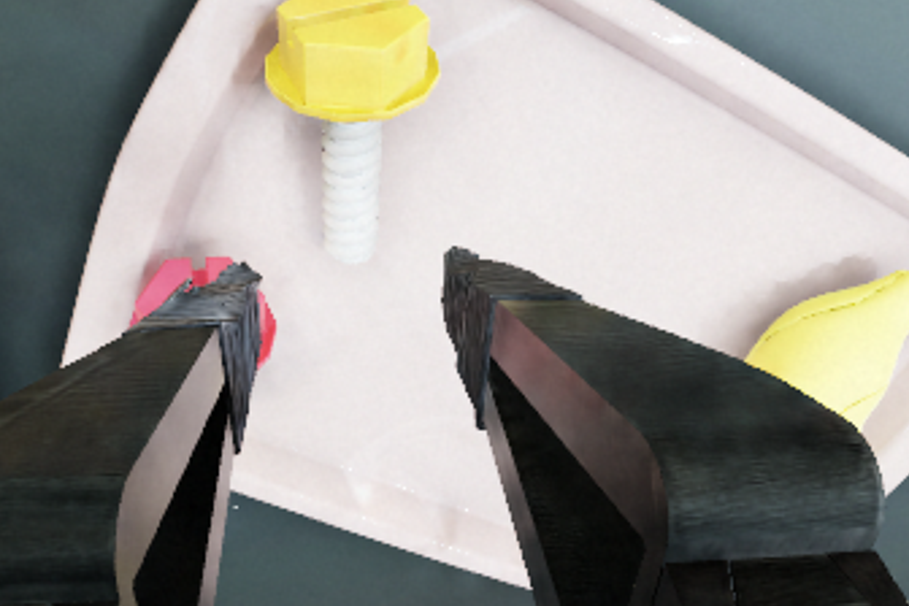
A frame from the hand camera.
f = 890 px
1. How far to the left or right of where the gripper is pointing is the yellow toy bolt located at 380,58? Measure in cm.
Right by 0.7 centimetres
2. can u tell if the surface at 179,182 is left or right of gripper
Left
3. How far in front of the end effector tip, along its axis, is the yellow toy bolt located at 380,58? Measure in cm.
2.9 centimetres
4. How far should the end effector advance along its axis to be level with the surface at 179,182? Measure in cm.
4.8 centimetres
